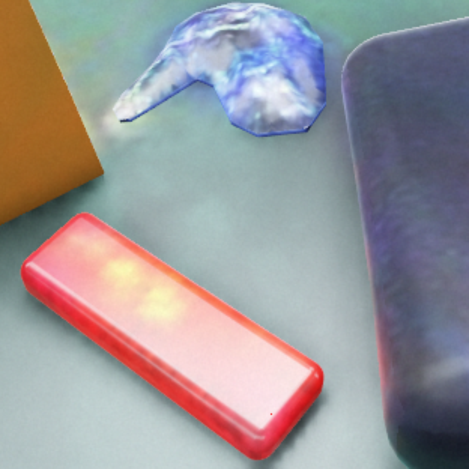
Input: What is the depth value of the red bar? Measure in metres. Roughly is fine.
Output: approx. 0.20 metres
